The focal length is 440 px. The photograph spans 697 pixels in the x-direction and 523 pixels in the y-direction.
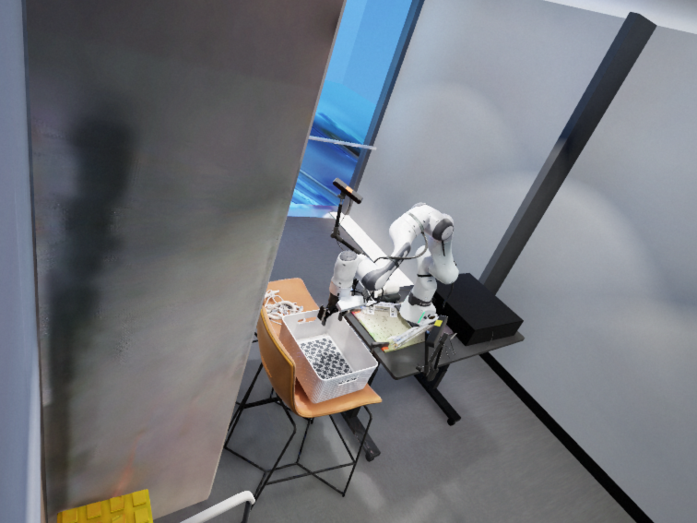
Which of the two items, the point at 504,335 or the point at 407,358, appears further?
the point at 504,335

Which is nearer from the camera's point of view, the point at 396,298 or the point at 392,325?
the point at 392,325

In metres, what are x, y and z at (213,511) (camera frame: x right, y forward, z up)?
(-0.424, 1.374, -0.785)

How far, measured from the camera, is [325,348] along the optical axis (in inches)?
80.45

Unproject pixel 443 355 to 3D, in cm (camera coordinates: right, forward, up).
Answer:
(48.7, 223.1, -48.0)

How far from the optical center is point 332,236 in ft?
7.661

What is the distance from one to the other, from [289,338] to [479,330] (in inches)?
41.71

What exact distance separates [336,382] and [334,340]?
0.368m

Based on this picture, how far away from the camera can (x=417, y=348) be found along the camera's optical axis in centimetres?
221.3

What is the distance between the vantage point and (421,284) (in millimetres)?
2209

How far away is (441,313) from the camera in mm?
2492

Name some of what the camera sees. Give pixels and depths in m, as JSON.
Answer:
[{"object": "tan chair", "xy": [285, 375], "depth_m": 1.609}, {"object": "white storage box", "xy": [312, 331], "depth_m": 2.083}, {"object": "white curved bar", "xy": [201, 519], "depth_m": 1.343}]

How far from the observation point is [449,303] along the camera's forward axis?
96.33 inches

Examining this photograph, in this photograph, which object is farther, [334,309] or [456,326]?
[456,326]

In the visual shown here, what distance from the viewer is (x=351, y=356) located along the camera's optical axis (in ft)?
6.528

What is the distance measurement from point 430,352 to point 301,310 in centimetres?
69.3

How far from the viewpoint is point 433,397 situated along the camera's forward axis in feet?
9.775
